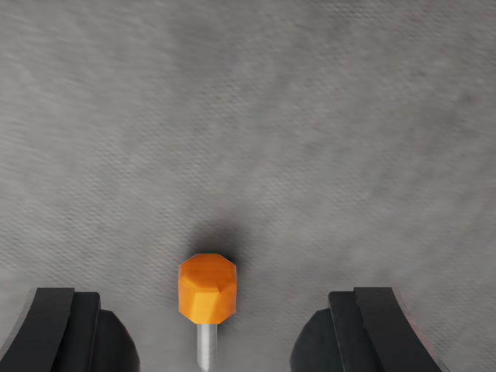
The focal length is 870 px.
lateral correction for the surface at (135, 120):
left
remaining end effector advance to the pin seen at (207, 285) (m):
0.02
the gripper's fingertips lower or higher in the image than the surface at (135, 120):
lower
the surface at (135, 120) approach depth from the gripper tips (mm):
27
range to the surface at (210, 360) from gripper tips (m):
0.04
